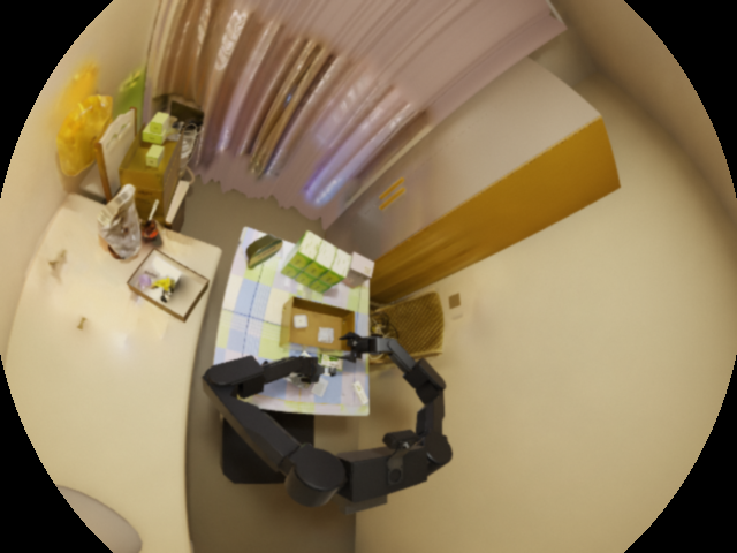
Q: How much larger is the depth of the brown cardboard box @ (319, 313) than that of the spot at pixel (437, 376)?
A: 0.287 metres.
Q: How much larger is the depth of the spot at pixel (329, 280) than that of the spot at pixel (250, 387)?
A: 0.556 metres.
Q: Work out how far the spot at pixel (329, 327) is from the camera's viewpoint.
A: 1.312 metres.
